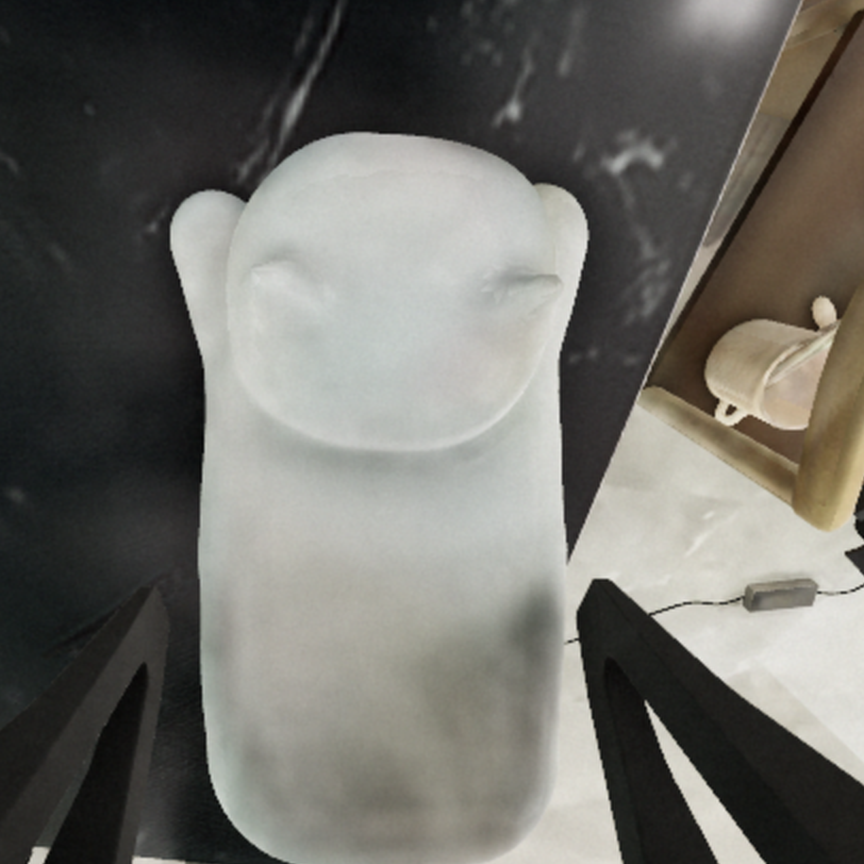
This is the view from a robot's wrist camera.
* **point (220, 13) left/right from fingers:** 3 cm to the left
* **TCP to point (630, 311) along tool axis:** 7 cm
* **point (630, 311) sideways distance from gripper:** 7 cm to the right
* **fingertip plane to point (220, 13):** 8 cm
